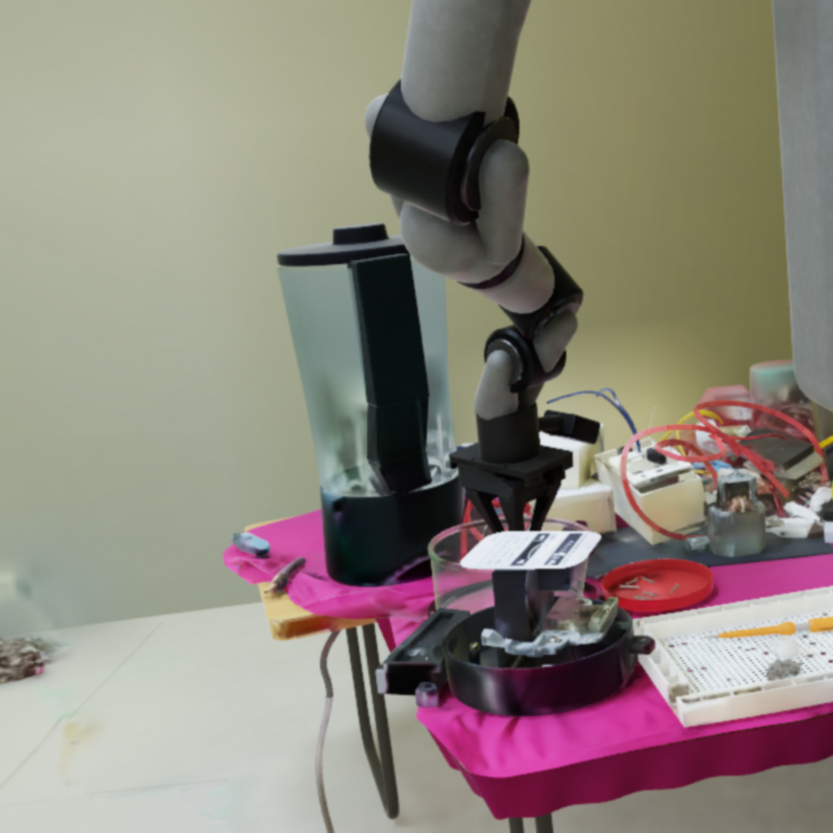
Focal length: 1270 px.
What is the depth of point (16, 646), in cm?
203.9
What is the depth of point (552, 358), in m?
1.090
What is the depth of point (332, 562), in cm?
130.7
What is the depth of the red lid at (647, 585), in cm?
124.7
